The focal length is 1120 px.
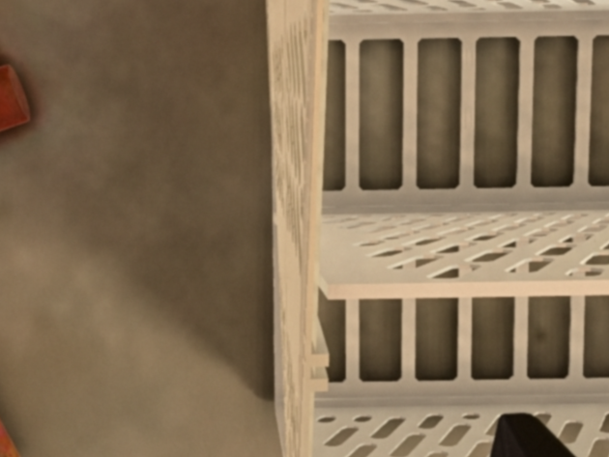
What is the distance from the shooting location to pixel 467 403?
0.482 meters

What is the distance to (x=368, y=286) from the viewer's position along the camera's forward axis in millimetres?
220

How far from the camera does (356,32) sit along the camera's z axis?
467 millimetres

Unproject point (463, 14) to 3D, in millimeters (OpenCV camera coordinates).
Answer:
(64, -87, 465)

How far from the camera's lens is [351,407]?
47.8 cm

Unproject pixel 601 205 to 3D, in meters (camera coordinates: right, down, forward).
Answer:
(0.124, -0.009, 0.478)

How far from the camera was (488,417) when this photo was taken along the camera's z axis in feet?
1.518

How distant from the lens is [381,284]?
0.221 m

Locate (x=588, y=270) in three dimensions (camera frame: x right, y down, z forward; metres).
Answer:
(0.063, 0.009, 0.256)

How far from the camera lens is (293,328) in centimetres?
27.0

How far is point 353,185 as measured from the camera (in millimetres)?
474

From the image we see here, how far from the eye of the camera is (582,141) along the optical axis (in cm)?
47.9
